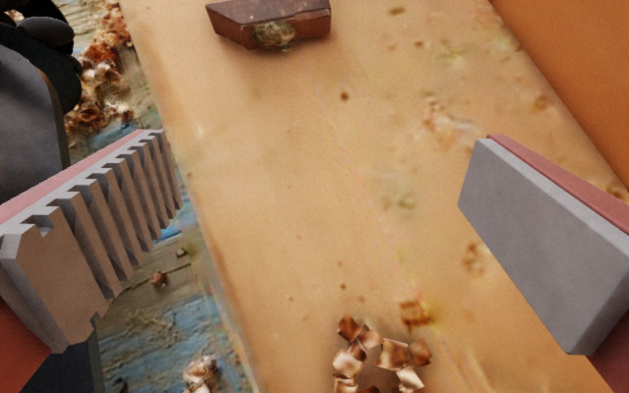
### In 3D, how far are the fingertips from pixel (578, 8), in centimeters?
around 16.8 cm

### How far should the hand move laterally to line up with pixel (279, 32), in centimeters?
left by 2.2 cm

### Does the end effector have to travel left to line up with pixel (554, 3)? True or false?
false

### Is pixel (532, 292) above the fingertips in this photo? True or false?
false

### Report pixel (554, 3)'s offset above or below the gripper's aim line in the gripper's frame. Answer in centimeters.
up by 3.8 cm

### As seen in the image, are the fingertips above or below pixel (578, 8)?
below

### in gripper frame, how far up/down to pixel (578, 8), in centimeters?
up by 3.6 cm

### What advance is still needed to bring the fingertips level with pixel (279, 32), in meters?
around 0.122 m

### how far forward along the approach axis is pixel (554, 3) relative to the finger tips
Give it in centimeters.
around 11.9 cm

